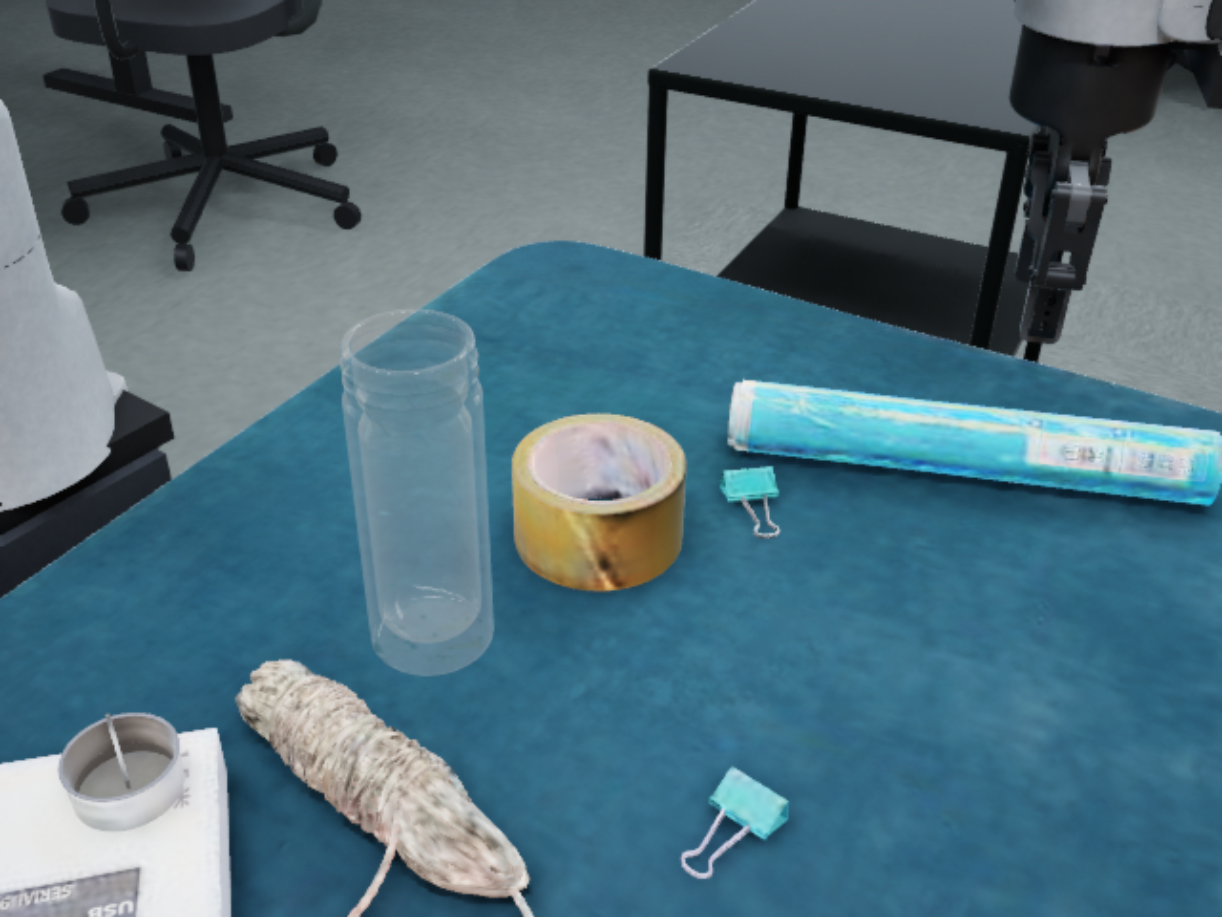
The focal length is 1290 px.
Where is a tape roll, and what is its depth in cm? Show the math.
Pixel: (657, 465)
Opposite edges: (514, 502), (685, 502)
Apparent span = 685 − 514 = 171 px
True span ≈ 9.8 cm
Depth = focal length × true span ÷ apparent span = 1290 × 9.8 ÷ 171 = 73.9 cm
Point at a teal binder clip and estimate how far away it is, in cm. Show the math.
Pixel: (741, 791)
Opposite edges: (700, 878), (763, 787)
Apparent span = √((763 − 700)² + (878 − 787)²) = 111 px
True span ≈ 5.3 cm
Depth = focal length × true span ÷ apparent span = 1290 × 5.3 ÷ 111 = 61.6 cm
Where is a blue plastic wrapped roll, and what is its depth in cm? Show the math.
Pixel: (1077, 455)
Opposite edges: (971, 477), (980, 407)
Apparent span = √((980 − 971)² + (477 − 407)²) = 71 px
True span ≈ 4.4 cm
Depth = focal length × true span ÷ apparent span = 1290 × 4.4 ÷ 71 = 79.9 cm
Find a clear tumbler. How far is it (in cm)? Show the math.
Pixel: (436, 501)
Opposite edges: (406, 309), (430, 676)
Apparent span = √((430 − 406)² + (676 − 309)²) = 368 px
True span ≈ 19.1 cm
Depth = focal length × true span ÷ apparent span = 1290 × 19.1 ÷ 368 = 67.0 cm
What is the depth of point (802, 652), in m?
0.696
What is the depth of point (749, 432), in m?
0.825
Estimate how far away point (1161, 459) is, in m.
0.787
